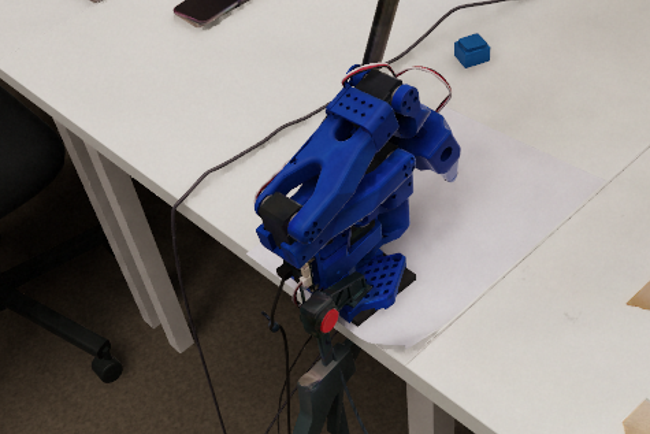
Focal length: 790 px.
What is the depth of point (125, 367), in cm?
170.4
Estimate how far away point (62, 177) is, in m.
2.170
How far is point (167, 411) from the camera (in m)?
1.612
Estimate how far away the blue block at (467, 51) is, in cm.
88.0
